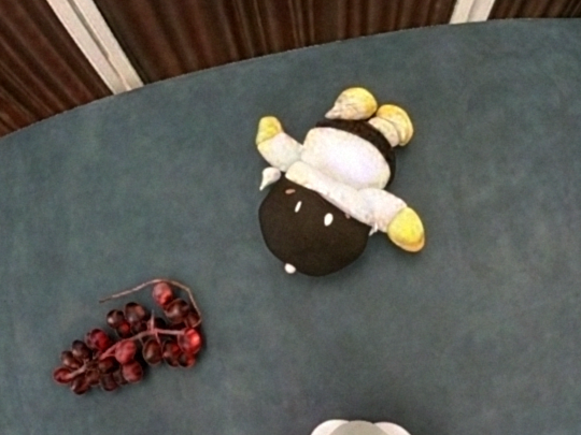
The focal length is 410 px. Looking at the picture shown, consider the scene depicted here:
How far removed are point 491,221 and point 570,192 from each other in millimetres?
97

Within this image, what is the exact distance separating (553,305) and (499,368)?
7.7cm

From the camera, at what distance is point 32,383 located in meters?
0.344

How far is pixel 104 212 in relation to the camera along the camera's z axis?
0.388 m

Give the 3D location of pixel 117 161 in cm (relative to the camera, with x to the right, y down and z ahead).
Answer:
(-18.1, -5.6, 40.3)

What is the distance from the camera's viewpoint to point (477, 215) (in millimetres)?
342

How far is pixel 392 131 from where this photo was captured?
0.338 m

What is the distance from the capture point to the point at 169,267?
362 millimetres

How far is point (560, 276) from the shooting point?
12.39 inches

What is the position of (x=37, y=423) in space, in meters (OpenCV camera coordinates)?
(-0.265, 0.203, 0.331)

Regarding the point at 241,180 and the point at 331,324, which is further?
the point at 241,180

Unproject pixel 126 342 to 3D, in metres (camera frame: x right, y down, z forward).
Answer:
(-0.137, 0.100, 0.311)

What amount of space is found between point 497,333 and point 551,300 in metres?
0.062

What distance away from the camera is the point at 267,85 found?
0.409 meters

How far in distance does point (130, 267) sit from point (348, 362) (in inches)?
8.36

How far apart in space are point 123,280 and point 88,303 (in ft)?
0.146

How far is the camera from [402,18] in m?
0.575

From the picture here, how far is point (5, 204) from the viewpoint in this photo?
40.9 centimetres

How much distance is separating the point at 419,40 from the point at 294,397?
0.380m
